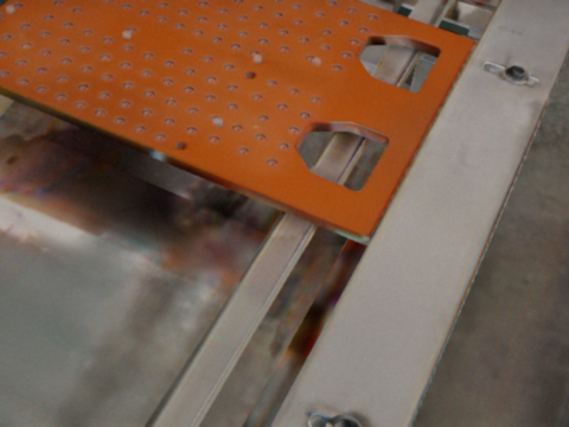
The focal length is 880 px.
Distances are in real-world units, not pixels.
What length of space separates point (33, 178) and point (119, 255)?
12.4 cm

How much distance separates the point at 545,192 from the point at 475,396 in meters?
0.247

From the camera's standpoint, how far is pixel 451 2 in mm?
806

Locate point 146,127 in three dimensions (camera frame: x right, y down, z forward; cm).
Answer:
(-10.1, -6.3, 64.3)

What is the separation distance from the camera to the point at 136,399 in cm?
67.8

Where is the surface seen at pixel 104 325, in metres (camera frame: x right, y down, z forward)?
(-0.147, 0.092, 0.719)

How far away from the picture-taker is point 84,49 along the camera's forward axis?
2.283ft

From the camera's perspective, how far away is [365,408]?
1.662ft

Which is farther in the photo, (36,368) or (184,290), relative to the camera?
(184,290)

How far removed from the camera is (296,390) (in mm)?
511

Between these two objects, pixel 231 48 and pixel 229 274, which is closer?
pixel 231 48

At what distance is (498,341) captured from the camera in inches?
29.13

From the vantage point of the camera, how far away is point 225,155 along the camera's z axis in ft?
2.069

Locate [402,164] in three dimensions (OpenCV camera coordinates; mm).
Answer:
(85, -36, 639)

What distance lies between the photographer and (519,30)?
2.463ft

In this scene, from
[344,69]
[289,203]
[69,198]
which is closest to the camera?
[289,203]

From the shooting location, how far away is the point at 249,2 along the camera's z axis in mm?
750

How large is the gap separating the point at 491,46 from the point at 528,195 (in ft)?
0.592

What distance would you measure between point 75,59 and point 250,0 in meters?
0.163

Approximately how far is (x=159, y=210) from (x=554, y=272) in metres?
0.361

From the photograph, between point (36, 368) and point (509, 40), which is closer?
point (36, 368)

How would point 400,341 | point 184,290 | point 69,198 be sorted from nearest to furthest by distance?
point 400,341
point 184,290
point 69,198

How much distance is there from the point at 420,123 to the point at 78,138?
0.354 m
